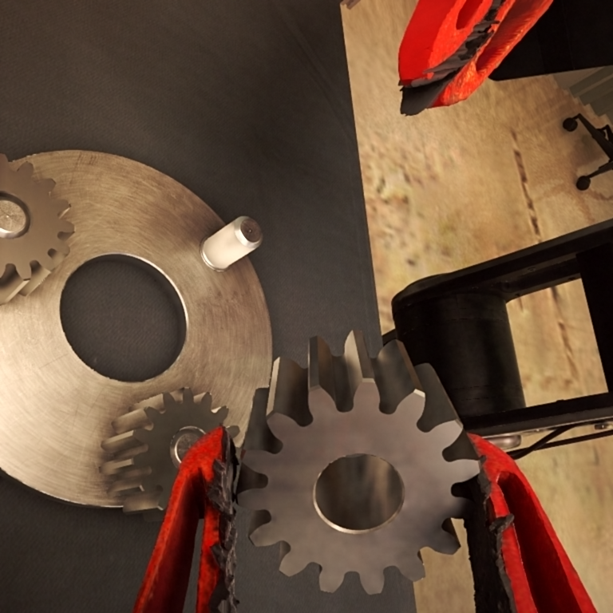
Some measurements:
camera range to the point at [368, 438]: 0.101 meters
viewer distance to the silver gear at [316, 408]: 0.099 meters
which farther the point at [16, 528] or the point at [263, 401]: the point at [16, 528]
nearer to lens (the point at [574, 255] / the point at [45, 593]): the point at [45, 593]
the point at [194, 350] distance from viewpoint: 0.244 meters
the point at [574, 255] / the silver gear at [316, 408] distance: 0.520 meters
